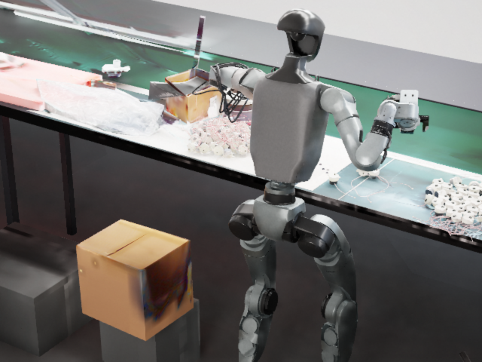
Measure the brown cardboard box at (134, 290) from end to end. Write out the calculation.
Actual size ≈ 38.8 cm
Endpoints: (132, 222), (137, 337)
Size in the image = sqrt((137 - 132)^2 + (337 - 222)^2) = 115 px
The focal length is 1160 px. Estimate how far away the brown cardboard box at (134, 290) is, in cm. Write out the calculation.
Distance = focal length * actual size / size in the image = 1160 * 38.8 / 115 = 391.4 cm
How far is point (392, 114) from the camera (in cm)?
310.8
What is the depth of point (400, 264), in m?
4.494
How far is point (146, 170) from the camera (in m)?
5.342
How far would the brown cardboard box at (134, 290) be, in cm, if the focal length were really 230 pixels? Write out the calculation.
Distance = focal length * actual size / size in the image = 230 * 38.8 / 115 = 77.6 cm
